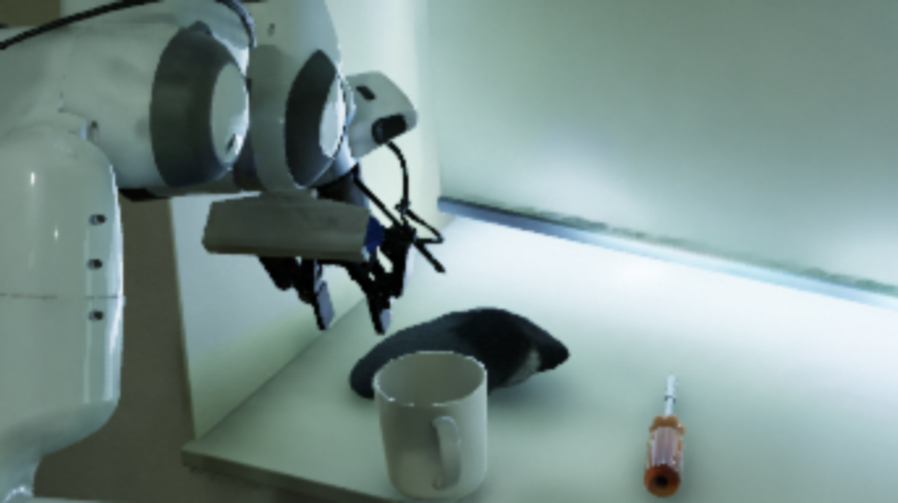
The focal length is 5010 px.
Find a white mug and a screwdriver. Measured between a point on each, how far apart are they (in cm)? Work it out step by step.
White mug: at (430, 412), depth ≈ 404.7 cm
Screwdriver: at (671, 430), depth ≈ 413.9 cm
Offset in the image plane ≈ 19.5 cm
Depth offset = 413.9 − 404.7 = 9.2 cm
Total distance = √(offset in the image plane² + depth offset²) = √(19.5² + 9.2²) = 21.6 cm
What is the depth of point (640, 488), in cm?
411.8
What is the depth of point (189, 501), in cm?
425.1
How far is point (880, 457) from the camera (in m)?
4.145
